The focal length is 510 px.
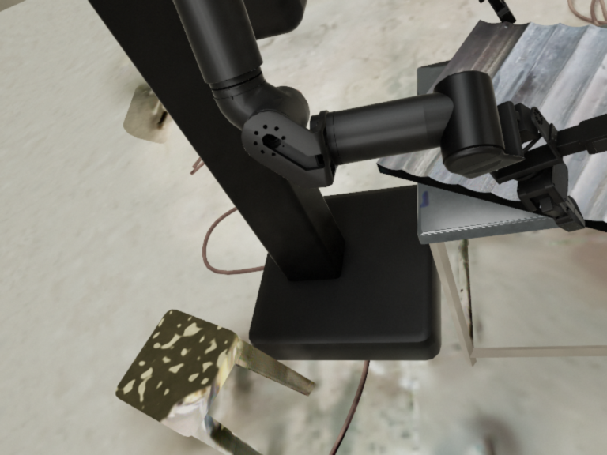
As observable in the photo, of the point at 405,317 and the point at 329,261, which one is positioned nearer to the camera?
the point at 405,317

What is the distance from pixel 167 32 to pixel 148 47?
5.7cm

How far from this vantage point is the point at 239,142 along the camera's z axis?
1.137m

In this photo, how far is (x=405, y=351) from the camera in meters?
1.377

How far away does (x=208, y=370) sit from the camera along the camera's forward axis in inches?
50.02

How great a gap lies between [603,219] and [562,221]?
0.063 metres

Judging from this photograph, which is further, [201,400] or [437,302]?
[437,302]

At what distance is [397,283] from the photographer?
146.1 centimetres

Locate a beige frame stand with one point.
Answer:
(460,313)

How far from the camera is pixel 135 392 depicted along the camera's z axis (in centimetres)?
131.1

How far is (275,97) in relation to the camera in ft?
2.274

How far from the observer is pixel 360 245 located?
5.220 ft

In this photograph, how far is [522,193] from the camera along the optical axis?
0.765m

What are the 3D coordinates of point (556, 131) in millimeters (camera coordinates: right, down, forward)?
(360, -136, 724)

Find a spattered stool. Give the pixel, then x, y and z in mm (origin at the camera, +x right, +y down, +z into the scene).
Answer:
(168, 369), at (-349, 367, 1318)

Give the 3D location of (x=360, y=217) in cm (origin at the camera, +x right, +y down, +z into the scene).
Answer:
(18.4, -3.2, 166.1)

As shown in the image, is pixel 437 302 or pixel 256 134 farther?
pixel 437 302

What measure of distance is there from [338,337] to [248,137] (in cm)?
88.7

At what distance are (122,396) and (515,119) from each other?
1.144 meters
